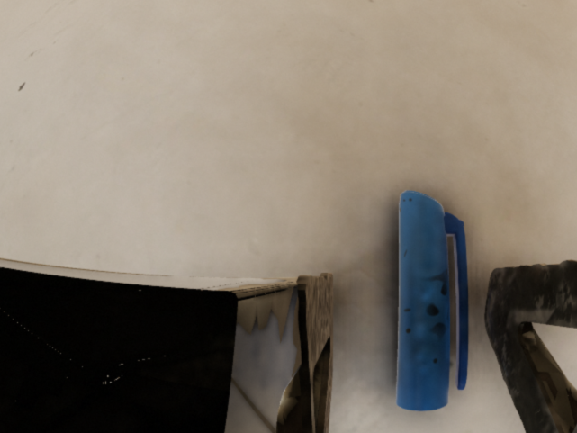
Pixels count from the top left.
Tell the distance of the fingers tips to point column 484, row 10.
[A] 0.12 m
[B] 0.04 m
[C] 0.05 m
[D] 0.08 m
[A] 0.12 m

Measured only along the gripper's pointing direction, how far away from the fingertips is point column 572, row 213?
[A] 0.02 m
[B] 0.01 m
[A] 0.02 m

Need depth of point column 301, row 266 from the camera.
[A] 0.15 m
[B] 0.03 m
[C] 0.09 m
[D] 0.05 m
[C] 0.09 m

What direction, left or right, puts the gripper in line with point column 301, row 266?
[A] right
[B] left
[B] left

Exercise: find the lateral displacement from the fingertips to point column 572, row 213.
[A] 0.06 m to the left
[B] 0.06 m to the right
[B] 0.06 m to the right

